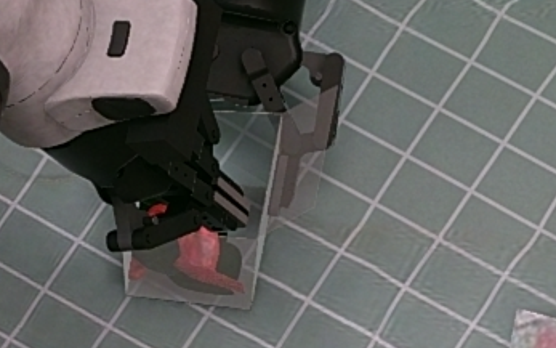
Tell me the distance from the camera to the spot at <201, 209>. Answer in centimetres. 224
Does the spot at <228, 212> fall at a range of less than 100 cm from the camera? No
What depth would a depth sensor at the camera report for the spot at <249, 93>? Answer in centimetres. 245
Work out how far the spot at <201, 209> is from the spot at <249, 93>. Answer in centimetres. 22
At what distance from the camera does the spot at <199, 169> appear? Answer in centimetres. 224
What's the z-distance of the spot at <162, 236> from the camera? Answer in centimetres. 220
